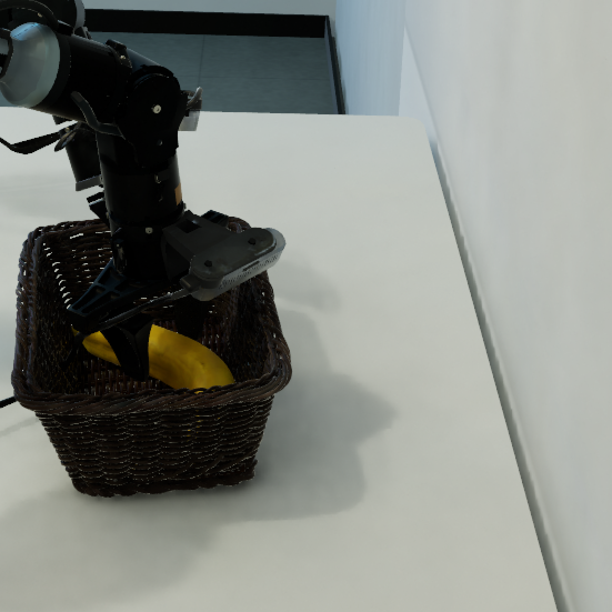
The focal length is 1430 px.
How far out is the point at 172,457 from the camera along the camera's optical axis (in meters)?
1.035

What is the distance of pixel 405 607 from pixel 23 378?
0.310 meters

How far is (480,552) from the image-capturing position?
3.321 ft

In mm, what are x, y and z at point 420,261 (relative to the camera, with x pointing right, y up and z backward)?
(113, 44, -1412)

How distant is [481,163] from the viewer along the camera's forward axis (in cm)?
138.2

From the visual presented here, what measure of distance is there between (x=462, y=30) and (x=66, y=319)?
1.855 feet

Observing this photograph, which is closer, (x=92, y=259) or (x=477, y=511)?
(x=477, y=511)

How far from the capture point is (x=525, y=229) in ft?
3.782

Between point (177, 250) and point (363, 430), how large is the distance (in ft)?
0.714

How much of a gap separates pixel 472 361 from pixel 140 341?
0.311m

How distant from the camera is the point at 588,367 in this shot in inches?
36.81

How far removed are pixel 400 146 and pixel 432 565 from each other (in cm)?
77.3

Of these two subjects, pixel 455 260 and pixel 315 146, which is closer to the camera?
pixel 455 260

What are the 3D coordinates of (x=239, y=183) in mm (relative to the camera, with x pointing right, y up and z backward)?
(-73, 134, -1565)

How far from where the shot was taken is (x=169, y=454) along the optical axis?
1.036 metres

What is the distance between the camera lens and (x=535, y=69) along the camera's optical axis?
1119 mm

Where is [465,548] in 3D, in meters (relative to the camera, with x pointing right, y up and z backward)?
(0.113, -0.171, -1.016)

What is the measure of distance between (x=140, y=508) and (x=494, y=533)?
0.843 feet

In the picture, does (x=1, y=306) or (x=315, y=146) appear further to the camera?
(x=315, y=146)

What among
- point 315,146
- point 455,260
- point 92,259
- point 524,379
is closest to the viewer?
point 524,379

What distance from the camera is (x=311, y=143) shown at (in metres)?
1.674

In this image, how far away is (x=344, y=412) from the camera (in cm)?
116.6

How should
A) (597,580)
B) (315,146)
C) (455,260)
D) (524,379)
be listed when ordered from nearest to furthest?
(597,580) < (524,379) < (455,260) < (315,146)
